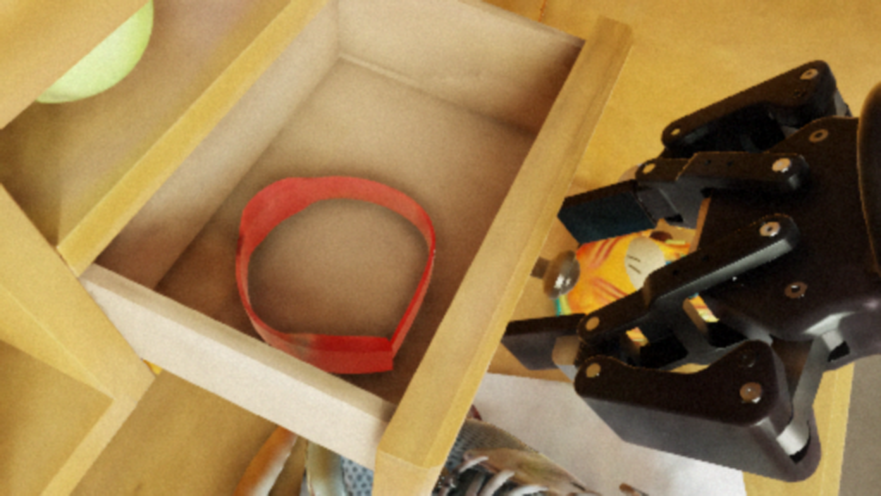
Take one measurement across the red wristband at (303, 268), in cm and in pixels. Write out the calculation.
True size: about 7.9 cm
Edge pixels: (236, 257), (426, 289)
Size in the image = sqrt((426 - 236)^2 + (289 - 257)^2) = 193 px
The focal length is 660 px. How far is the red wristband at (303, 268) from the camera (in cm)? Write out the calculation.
Distance from the camera = focal length * true size / size in the image = 660 * 7.9 / 193 = 27.0 cm
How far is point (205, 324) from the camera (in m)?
0.20
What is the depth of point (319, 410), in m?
0.22
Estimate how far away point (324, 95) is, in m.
0.34
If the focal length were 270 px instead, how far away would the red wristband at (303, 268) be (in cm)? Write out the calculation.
Distance from the camera = focal length * true size / size in the image = 270 * 7.9 / 193 = 11.1 cm
